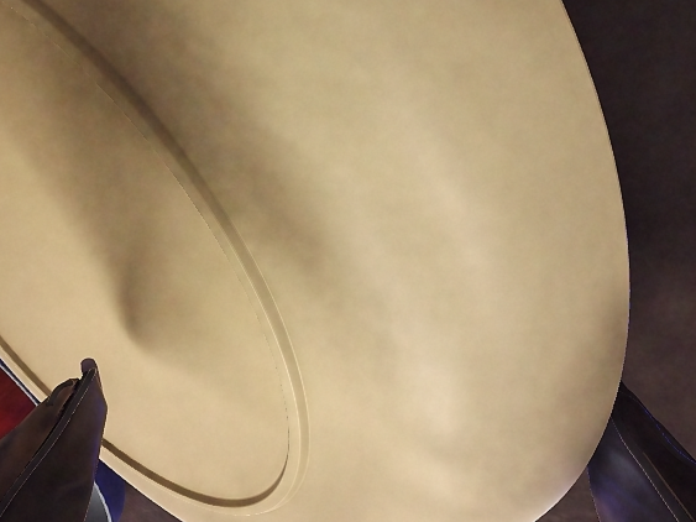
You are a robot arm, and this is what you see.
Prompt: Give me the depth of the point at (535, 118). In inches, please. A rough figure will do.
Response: 3 inches

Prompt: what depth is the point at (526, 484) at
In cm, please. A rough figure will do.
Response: 10 centimetres

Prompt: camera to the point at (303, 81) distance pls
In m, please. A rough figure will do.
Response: 0.07 metres

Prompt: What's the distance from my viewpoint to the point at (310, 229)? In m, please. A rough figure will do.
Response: 0.08 metres

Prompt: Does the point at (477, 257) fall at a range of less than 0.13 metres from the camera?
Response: yes

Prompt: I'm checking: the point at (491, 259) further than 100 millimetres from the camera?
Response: no

